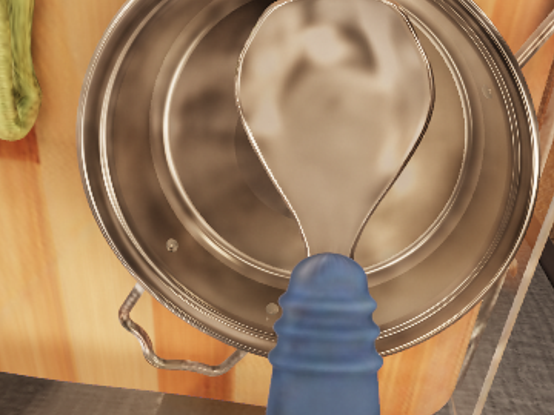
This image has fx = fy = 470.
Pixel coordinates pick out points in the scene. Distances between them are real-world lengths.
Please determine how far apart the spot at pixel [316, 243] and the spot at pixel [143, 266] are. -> ~55 millimeters
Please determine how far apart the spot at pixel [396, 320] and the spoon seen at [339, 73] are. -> ~67 millimeters
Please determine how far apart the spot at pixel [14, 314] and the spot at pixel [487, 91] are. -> ~169 millimeters
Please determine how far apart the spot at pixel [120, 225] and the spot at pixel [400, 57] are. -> ~76 millimeters
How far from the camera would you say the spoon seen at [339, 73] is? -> ~84 millimeters
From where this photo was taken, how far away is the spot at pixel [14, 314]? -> ~172 millimeters
